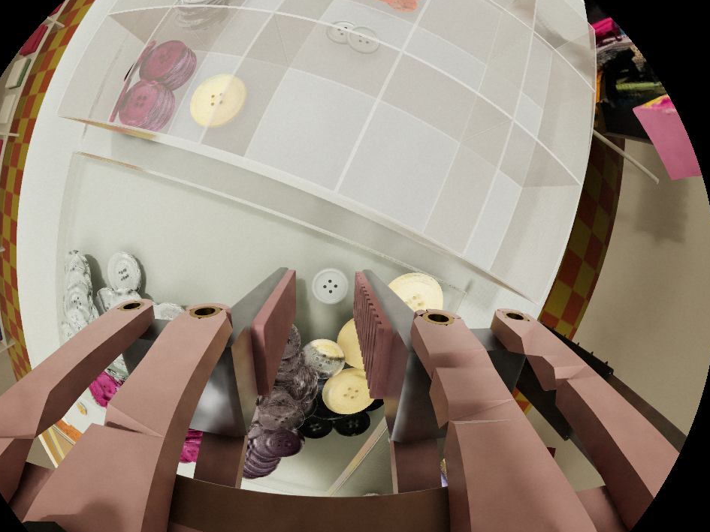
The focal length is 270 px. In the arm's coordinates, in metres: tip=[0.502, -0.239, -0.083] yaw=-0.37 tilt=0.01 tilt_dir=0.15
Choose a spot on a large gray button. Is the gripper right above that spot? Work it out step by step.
Large gray button: at (118, 277)
Where the gripper would land: (325, 284)
Error right in the picture: about -0.120 m
Error up in the picture: about 0.002 m
Picture right, in the arm's axes = (cos(yaw), sin(yaw)) = (cos(-0.37), sin(-0.37)) = (0.932, -0.362)
Picture up, in the arm's axes = (-sin(yaw), cos(yaw)) = (0.362, 0.932)
Move = error right * picture right + error up * picture up = -0.120 * (0.932, -0.362) + 0.002 * (0.362, 0.932) = (-0.111, 0.045) m
New position = tip + move = (0.502, -0.239) + (-0.111, 0.045) = (0.391, -0.194) m
Distance to move = sqrt((-0.111)^2 + 0.045^2) = 0.120 m
Lined up (within 0.02 m)? 0.120 >= 0.02, so no
